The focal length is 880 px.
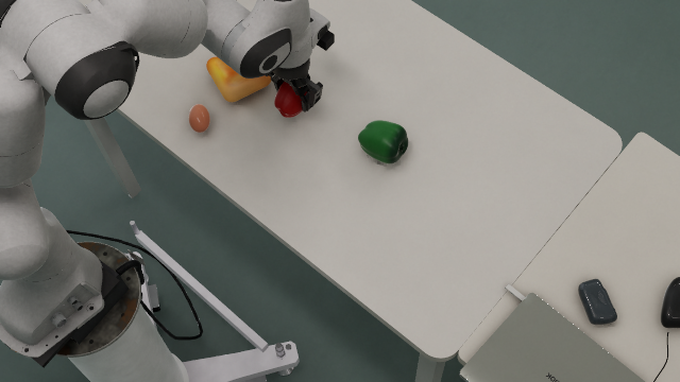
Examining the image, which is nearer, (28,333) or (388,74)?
(28,333)

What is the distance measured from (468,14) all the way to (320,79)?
4.128 ft

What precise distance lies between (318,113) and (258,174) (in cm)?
18.2

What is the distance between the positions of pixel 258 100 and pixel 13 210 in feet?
2.10

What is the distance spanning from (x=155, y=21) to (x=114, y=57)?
0.09 metres

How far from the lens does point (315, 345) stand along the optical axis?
243.8 centimetres

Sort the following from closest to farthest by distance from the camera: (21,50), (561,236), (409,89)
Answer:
1. (21,50)
2. (561,236)
3. (409,89)

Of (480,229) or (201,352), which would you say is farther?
(201,352)

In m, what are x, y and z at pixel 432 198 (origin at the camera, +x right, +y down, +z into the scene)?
(0.179, 0.015, 1.693)

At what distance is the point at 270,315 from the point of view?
8.141 feet

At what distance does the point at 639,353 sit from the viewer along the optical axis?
60.70 inches

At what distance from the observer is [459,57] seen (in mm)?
1841

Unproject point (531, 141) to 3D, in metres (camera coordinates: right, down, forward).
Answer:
(0.380, -0.098, 1.743)

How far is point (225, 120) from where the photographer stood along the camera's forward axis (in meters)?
1.79

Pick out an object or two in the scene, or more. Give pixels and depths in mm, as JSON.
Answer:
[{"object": "green bell pepper", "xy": [393, 140], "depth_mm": 1667}, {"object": "dark grey small block", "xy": [593, 307], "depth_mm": 1556}, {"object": "brown egg", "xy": [198, 119], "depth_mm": 1746}]

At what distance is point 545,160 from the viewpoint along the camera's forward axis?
1723 mm

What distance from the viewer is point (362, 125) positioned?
177.3 centimetres

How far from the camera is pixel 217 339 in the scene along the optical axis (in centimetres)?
245.5
